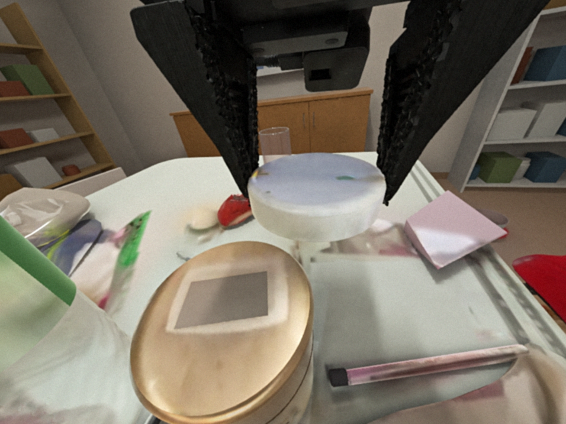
**distance from camera to the point at (320, 77) (cm)? Leave out the unit.**
14.7

**Determine whether the point at (456, 242) or the point at (161, 65) is closer to the camera.**
point at (161, 65)

**Estimate the distance between the camera and the pink pen seen at (470, 356). [cm] Leave out the unit.**
13.5

**From the camera's point of view, which is nearer: the point at (485, 387) or the point at (290, 385)?**
point at (290, 385)

**How far into the scene is the white jar lid seen at (306, 185), counting from the camera (cm)? Leave out the unit.**
8.9

